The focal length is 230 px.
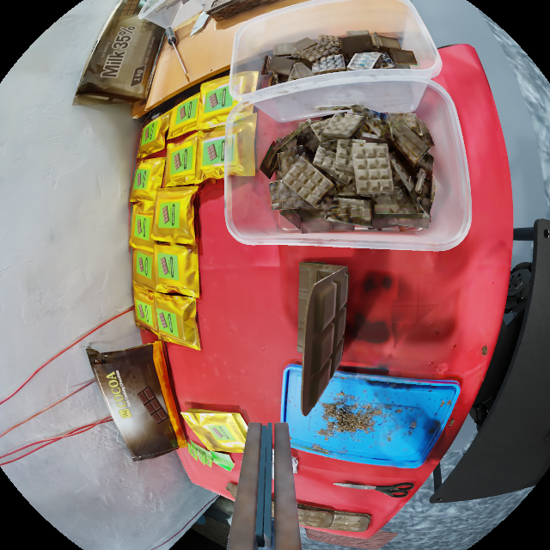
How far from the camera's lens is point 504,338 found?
0.945ft

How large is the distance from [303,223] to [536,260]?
12.27 inches

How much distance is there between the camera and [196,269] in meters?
0.318

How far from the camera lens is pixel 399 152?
0.565 ft

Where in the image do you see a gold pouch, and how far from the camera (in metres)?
[180,317], 0.328 metres

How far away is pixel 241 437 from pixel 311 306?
328 millimetres

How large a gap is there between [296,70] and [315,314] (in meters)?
0.250

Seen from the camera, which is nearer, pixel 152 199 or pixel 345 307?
pixel 345 307

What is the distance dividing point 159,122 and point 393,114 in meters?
0.369

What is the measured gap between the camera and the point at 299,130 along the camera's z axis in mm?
175

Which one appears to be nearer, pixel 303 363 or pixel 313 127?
pixel 303 363

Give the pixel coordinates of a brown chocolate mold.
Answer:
(320,360)

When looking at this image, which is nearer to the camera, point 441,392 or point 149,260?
point 441,392

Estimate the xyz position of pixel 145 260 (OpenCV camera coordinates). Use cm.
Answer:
(-22.7, -2.5, 36.2)

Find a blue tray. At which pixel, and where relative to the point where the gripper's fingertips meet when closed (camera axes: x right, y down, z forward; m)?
(403, 443), offset (0.181, 0.159, 0.137)

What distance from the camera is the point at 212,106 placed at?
0.255m

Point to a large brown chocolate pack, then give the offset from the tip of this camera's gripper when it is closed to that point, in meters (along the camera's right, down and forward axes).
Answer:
(148, 388), offset (-0.238, 0.142, 0.268)

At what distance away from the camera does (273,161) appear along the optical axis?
0.703 feet

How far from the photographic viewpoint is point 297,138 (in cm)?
18.9

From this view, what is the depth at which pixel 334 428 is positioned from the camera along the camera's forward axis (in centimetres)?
26.3

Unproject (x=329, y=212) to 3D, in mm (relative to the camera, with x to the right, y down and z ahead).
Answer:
(42, -48, 171)
